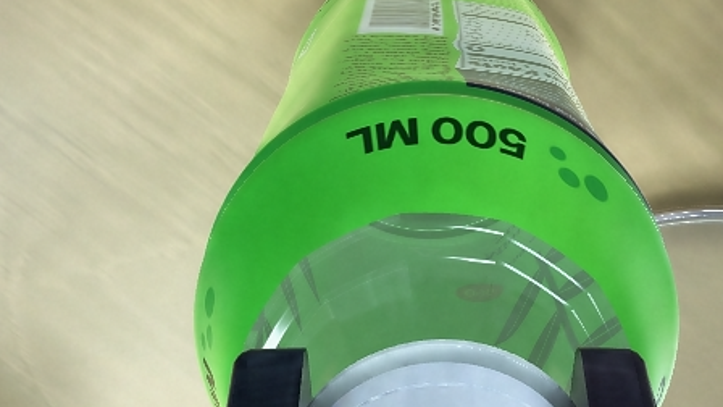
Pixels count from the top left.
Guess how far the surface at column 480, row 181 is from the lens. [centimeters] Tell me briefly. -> It's 13.1 centimetres away.
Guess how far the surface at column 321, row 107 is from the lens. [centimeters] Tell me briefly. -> It's 15.1 centimetres away.
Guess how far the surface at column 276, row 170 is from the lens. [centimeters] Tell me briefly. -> It's 14.3 centimetres away.
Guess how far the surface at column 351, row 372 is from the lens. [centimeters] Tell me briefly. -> It's 11.4 centimetres away.
